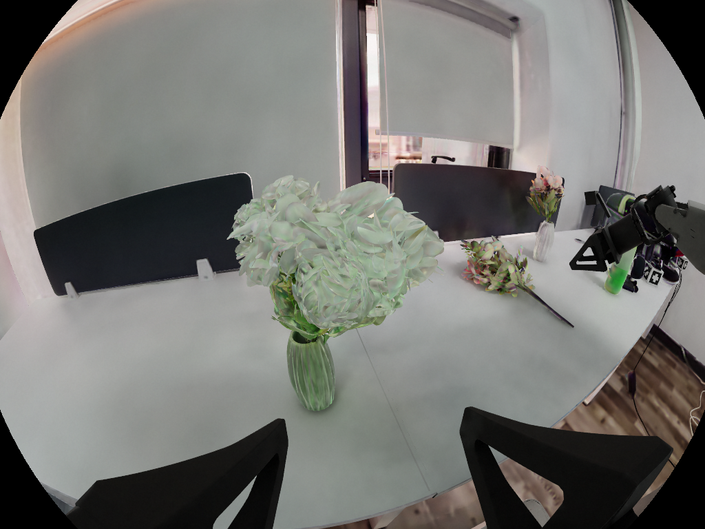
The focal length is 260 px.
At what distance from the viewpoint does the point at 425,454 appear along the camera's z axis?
0.247 m

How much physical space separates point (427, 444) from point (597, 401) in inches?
57.99

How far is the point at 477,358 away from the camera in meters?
0.382

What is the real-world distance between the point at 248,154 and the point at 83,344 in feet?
2.222

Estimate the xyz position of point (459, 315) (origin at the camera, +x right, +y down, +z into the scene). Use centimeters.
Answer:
(21.4, 10.1, 48.8)

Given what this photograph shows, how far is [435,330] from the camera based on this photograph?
45.3cm

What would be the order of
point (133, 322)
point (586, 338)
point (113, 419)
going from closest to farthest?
point (113, 419) → point (586, 338) → point (133, 322)

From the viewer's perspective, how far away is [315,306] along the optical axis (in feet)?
0.473

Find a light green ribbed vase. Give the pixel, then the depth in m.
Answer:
(312,386), 0.277 m

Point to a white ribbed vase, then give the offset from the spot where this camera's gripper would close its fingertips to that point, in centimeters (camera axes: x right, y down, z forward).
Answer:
(542, 237), offset (57.0, -14.6, 56.7)

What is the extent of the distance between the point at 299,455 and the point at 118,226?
2.254 feet

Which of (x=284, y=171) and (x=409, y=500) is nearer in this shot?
(x=409, y=500)

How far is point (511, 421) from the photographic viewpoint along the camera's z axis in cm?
6.1

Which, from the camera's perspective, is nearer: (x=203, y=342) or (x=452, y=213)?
(x=203, y=342)

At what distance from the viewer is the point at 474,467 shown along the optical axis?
2.72 inches

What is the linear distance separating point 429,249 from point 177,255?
645 millimetres

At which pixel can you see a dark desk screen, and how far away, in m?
(191, 218), 0.555 m

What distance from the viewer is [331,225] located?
160 mm

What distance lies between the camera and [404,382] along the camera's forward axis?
1.157 ft

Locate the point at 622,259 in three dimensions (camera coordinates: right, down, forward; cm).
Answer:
(75.0, -1.4, 45.2)
